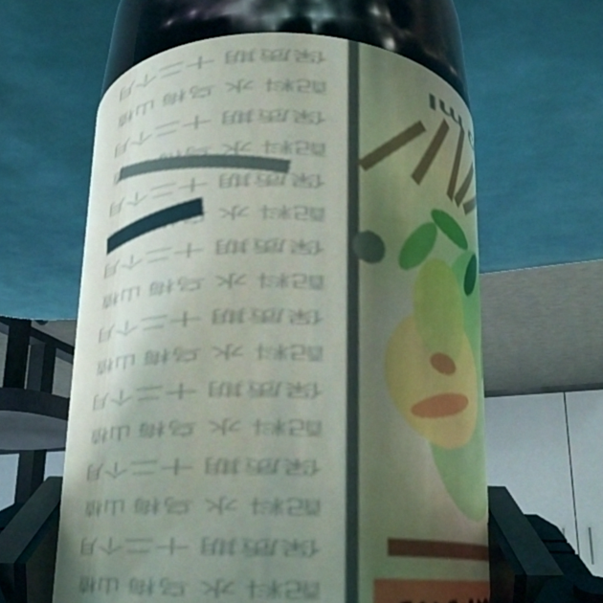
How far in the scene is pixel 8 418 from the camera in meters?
2.002

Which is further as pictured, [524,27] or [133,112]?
[524,27]

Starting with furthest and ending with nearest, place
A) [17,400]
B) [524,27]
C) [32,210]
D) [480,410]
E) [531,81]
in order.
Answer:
[17,400] > [32,210] > [531,81] > [524,27] > [480,410]

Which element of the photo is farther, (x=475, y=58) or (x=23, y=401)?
(x=23, y=401)

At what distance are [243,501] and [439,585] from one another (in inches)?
1.14

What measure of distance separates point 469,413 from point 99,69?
0.151 m

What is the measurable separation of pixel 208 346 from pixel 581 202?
22.2 cm

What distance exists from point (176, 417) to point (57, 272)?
0.271 metres

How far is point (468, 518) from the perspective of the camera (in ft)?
0.396

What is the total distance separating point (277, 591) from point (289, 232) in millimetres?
47

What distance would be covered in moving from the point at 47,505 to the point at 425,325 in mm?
65

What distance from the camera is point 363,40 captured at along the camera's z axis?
13.1cm

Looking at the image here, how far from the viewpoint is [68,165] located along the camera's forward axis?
27.8cm

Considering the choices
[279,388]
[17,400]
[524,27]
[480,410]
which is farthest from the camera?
[17,400]

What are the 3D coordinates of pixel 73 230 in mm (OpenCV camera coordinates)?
(-87, -27, 327)

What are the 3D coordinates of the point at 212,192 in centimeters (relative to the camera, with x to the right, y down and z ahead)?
(-1.2, -1.5, 12.2)

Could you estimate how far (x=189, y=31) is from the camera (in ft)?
0.433

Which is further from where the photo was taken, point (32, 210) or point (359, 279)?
point (32, 210)

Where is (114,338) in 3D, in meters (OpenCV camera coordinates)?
(-0.027, 0.005, 0.123)

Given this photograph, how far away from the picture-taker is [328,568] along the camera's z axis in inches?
4.16

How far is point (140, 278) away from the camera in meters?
0.123

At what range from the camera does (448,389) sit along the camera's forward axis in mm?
123

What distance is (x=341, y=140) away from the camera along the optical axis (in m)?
0.124
